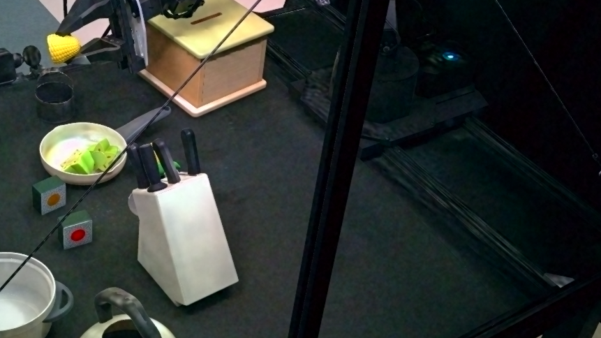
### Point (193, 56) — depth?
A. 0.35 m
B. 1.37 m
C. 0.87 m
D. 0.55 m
B

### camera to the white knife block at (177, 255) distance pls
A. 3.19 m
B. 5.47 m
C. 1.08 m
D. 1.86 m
C

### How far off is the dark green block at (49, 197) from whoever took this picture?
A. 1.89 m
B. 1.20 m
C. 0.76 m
B

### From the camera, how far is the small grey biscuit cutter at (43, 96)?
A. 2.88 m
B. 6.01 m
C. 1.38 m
C

